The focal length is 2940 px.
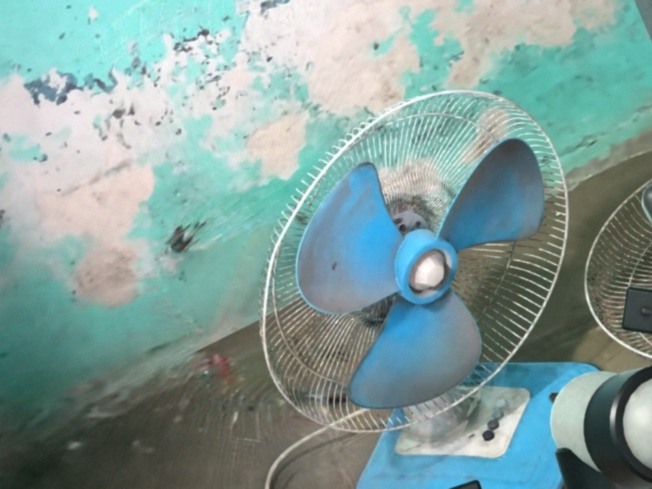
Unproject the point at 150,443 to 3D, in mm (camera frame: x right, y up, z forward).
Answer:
(-225, -255, 3775)

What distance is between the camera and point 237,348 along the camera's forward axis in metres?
3.849

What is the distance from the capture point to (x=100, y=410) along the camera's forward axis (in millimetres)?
3868

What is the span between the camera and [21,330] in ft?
12.477

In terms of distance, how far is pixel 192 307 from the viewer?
384.7cm

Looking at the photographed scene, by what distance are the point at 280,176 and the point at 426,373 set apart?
1.714ft

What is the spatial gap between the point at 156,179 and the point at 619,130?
615 millimetres

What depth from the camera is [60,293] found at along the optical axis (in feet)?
12.421

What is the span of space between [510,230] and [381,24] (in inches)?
18.00

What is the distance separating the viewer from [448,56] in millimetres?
3732

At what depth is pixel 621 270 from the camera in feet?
11.992

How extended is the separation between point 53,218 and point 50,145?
0.108 meters

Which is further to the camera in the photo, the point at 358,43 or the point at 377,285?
the point at 358,43

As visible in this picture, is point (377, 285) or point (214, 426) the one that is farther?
point (214, 426)

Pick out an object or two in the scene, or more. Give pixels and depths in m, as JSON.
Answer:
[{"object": "blue fan blade", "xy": [404, 370], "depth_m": 3.319}, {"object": "white power cord", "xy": [300, 441], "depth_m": 3.601}, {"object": "white back wire guard", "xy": [407, 220], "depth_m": 3.282}]

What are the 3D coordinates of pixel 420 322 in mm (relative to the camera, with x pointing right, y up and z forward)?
(106, -87, 3297)

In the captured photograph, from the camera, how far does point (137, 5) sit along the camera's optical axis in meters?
3.587
